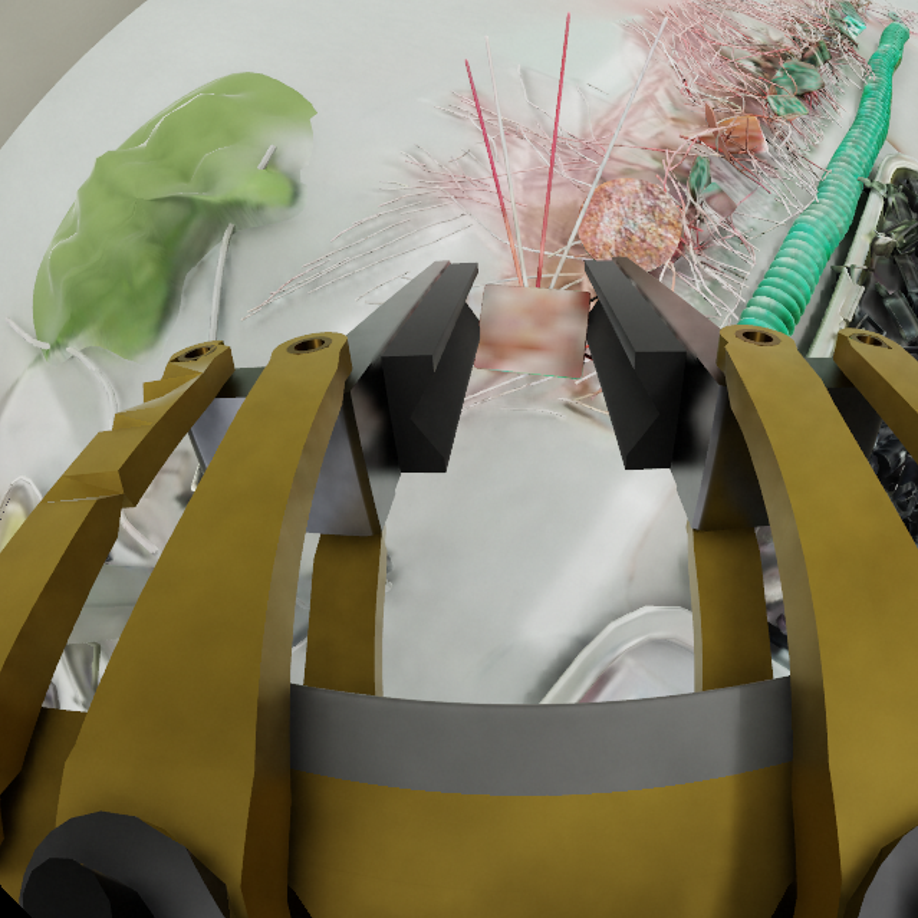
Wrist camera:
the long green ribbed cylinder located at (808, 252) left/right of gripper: right
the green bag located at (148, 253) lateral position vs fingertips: left by 231 mm
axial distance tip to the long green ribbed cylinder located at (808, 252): 101 mm
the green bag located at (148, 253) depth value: 230 mm
